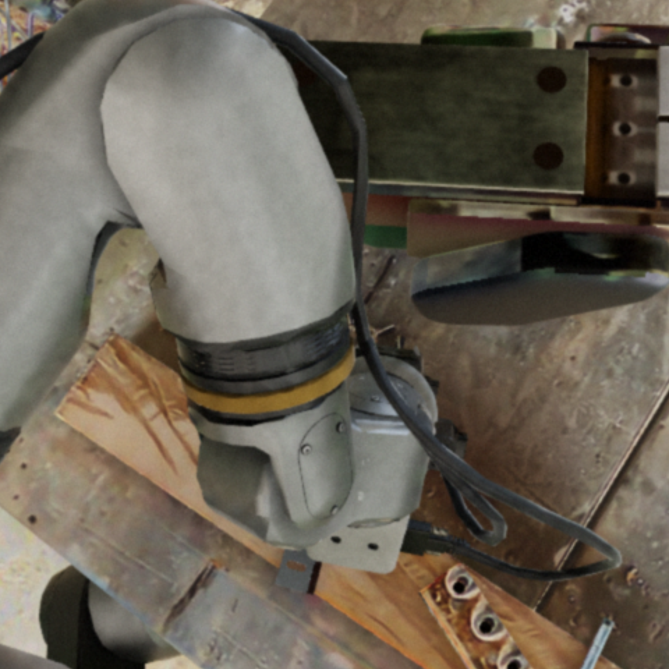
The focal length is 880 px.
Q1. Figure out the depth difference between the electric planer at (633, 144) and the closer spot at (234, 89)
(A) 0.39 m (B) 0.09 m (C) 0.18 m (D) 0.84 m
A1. (C)

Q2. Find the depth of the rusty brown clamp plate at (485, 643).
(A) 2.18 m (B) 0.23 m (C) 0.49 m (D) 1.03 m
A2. (C)

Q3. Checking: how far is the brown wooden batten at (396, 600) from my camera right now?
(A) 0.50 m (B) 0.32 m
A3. (A)

